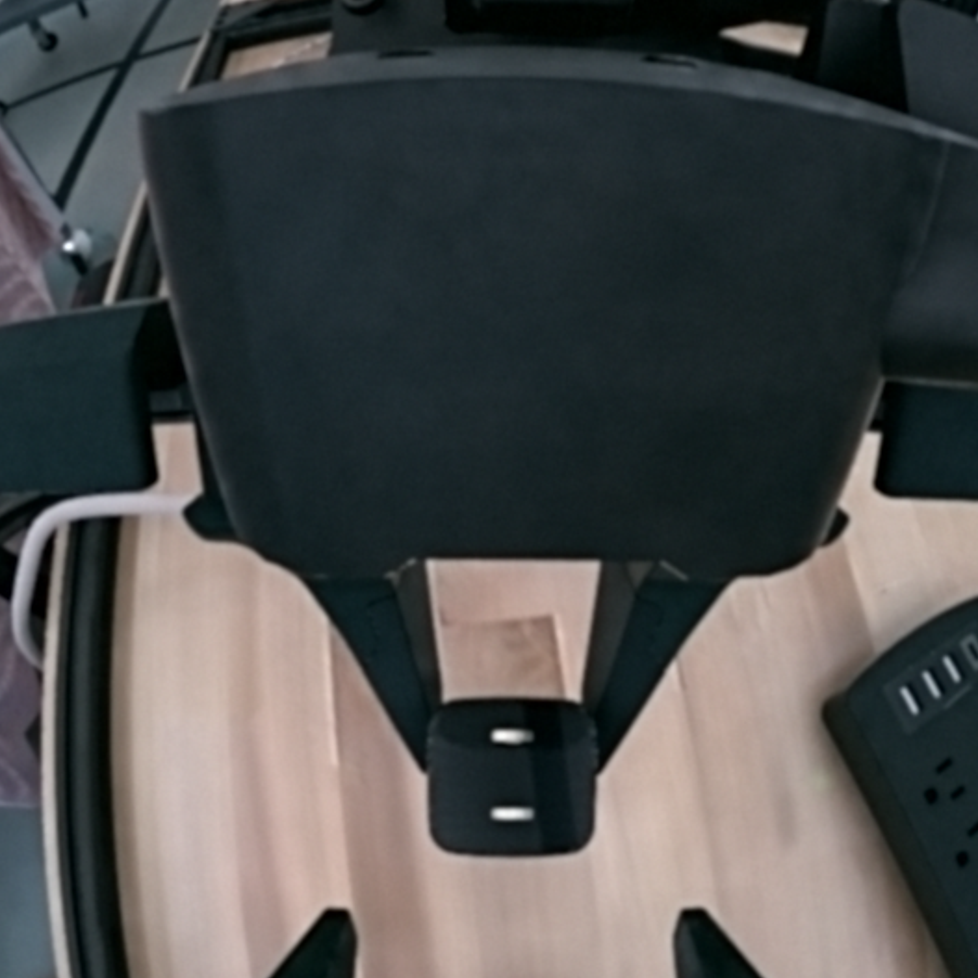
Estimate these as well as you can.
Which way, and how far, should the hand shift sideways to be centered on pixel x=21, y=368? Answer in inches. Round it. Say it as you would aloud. left three inches
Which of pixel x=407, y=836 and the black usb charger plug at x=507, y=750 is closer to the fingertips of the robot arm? the black usb charger plug at x=507, y=750
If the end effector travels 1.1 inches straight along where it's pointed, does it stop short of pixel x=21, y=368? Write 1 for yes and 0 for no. 0
